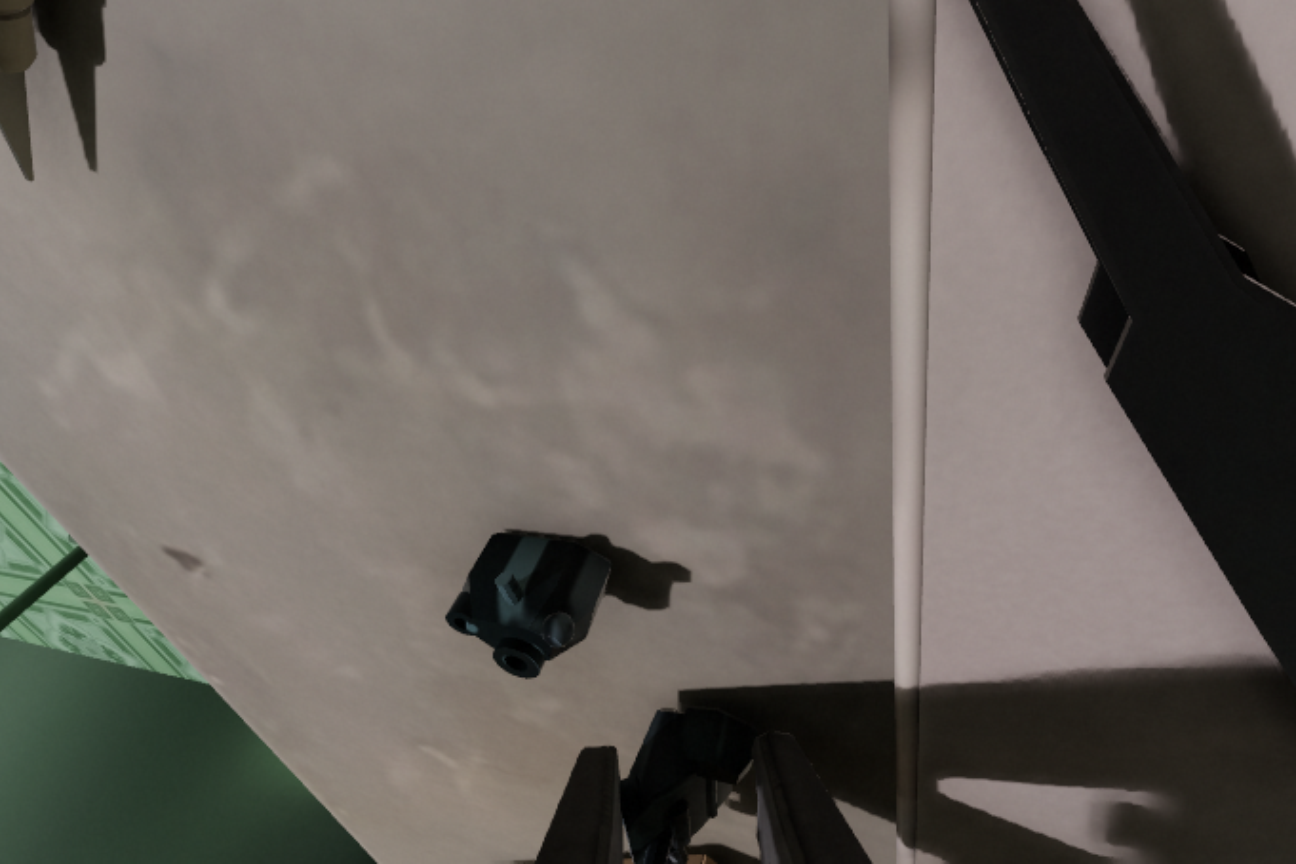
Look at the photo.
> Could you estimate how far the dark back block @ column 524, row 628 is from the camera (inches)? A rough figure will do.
approx. 3 inches
